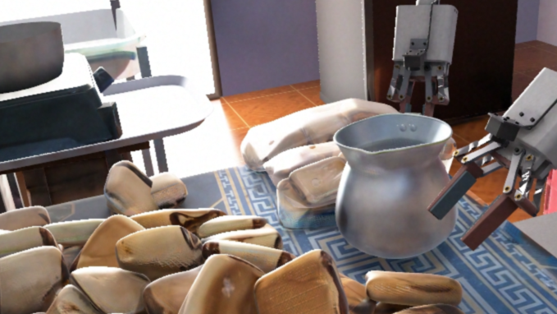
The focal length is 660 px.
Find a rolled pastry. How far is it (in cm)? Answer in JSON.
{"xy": [169, 256], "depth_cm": 76.7}
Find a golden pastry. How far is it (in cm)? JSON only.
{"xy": [430, 291], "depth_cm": 76.5}
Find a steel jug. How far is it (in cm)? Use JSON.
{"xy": [381, 220], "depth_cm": 85.9}
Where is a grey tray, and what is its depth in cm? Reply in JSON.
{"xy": [161, 106], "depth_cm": 141.4}
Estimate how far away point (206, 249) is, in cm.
80.7
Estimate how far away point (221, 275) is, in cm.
68.3
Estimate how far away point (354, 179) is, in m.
0.878
